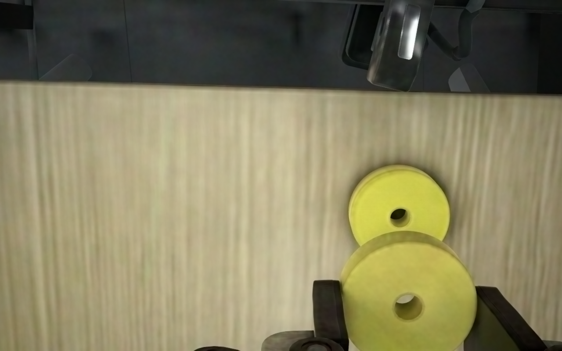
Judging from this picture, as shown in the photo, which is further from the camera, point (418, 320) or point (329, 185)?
point (329, 185)

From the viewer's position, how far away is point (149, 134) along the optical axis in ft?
0.75

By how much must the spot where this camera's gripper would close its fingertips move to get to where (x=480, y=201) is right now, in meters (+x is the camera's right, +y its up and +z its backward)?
(0.043, 0.029, -0.062)

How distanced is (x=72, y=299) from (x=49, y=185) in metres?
0.05

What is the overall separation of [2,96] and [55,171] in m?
0.03

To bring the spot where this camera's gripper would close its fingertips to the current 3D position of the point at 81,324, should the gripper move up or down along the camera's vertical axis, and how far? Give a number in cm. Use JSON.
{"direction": "down", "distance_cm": 2.2}

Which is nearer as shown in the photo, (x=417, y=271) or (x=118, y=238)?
(x=417, y=271)

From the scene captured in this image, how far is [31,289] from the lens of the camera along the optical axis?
0.801 ft

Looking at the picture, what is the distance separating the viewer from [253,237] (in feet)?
0.77

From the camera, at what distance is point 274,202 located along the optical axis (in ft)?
0.76

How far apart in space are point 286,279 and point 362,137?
0.210 feet

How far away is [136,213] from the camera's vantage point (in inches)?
9.26

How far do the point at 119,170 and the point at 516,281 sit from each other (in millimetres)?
161

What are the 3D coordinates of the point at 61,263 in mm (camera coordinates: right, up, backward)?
(-88, -35, -241)

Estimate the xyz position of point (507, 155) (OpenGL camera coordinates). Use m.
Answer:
(0.085, 0.008, -0.225)

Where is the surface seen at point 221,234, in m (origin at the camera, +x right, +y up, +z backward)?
(-0.023, -0.023, -0.236)

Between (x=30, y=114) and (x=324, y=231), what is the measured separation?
0.398ft

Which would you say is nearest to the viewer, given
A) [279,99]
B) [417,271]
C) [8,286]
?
[417,271]

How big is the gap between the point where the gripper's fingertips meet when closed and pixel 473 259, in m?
0.08

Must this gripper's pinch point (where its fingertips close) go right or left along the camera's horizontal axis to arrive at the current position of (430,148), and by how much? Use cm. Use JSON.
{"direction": "right", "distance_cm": 2.3}

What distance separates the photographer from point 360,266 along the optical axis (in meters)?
0.15

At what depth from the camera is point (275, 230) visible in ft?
0.77

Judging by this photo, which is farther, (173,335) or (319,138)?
(173,335)

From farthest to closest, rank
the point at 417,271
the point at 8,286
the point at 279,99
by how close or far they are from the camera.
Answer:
the point at 8,286 → the point at 279,99 → the point at 417,271

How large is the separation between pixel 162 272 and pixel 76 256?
3.5cm

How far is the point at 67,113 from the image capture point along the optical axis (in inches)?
8.95

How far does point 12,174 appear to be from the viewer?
0.766 feet
